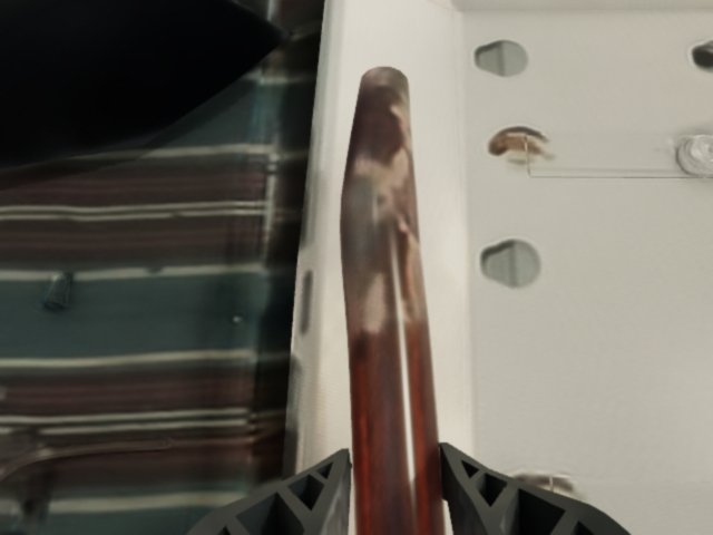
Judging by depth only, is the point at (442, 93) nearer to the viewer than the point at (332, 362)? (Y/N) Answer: N.
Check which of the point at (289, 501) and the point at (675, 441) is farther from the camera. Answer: The point at (675, 441).
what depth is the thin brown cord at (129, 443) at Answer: 7.6 inches.
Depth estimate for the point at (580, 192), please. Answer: 8.0 inches.
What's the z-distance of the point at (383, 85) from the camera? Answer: 5.6 inches.
